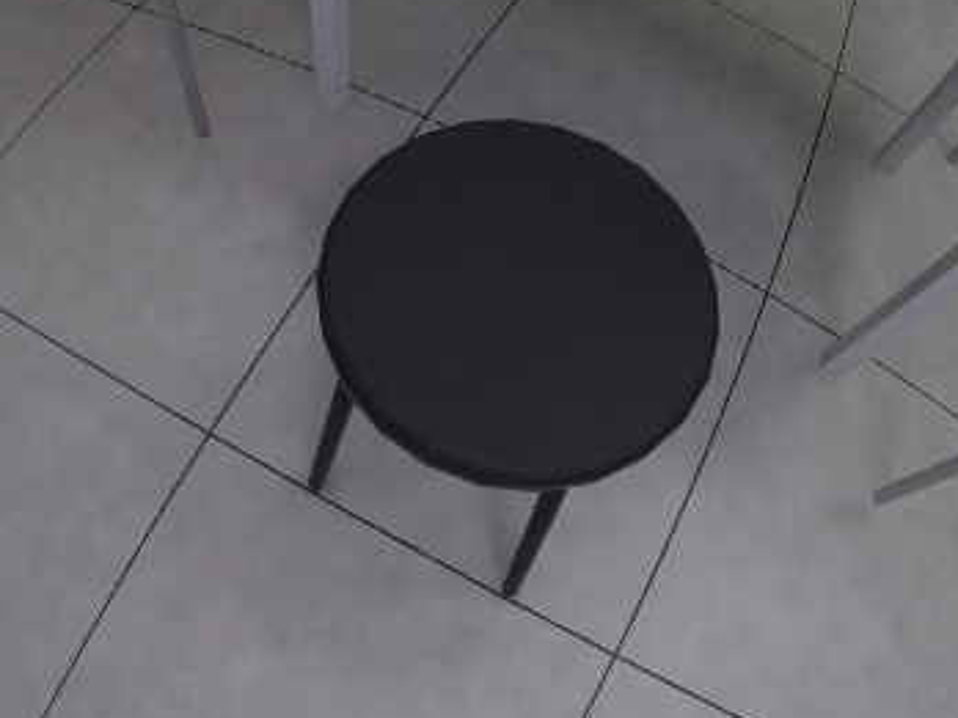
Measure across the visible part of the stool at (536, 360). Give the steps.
Real span: about 29.5 cm
Opposite edges: (322, 242), (671, 434)
Span in the image = sqrt((671 - 322)^2 + (434 - 242)^2) = 398 px
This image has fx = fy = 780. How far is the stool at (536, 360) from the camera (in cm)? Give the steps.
Depth = focal length * real span / span in the image = 780 * 29.5 / 398 = 57.8 cm
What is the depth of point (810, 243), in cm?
114.1
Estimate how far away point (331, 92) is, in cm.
111.2
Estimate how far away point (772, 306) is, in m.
1.102
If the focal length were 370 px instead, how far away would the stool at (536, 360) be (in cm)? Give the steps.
Depth = focal length * real span / span in the image = 370 * 29.5 / 398 = 27.4 cm
